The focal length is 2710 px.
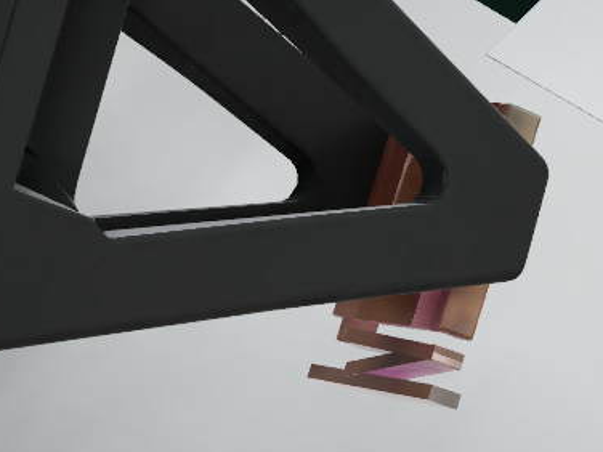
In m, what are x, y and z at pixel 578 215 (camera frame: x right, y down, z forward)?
(0.042, -0.002, 0.409)

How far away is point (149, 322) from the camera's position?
28.0 cm

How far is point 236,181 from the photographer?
0.412m

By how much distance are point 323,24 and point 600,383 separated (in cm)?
11.5

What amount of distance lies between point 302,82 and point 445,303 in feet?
0.127

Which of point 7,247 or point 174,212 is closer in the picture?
point 7,247

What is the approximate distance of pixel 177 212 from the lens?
0.329 metres

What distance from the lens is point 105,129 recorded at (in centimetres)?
41.7

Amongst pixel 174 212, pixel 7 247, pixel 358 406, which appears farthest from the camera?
pixel 358 406

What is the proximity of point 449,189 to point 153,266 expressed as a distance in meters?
0.042

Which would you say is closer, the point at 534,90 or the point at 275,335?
the point at 275,335

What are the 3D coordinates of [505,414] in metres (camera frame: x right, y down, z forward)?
(0.029, 0.027, 0.386)

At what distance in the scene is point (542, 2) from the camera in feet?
1.430

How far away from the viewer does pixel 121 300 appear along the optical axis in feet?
0.907

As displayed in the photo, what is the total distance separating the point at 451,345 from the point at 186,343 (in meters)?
0.038

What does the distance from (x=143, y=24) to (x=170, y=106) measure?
9.2cm

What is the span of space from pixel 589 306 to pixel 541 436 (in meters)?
0.025

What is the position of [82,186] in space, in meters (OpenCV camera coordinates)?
(-0.033, -0.006, 0.410)

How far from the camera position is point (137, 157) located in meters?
0.414

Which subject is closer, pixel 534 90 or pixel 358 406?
pixel 358 406

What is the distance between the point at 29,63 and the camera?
265 millimetres

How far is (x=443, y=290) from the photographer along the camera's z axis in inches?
12.34

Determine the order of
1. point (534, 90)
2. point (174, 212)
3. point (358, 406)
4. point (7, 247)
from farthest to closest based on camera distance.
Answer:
point (534, 90) > point (358, 406) > point (174, 212) > point (7, 247)
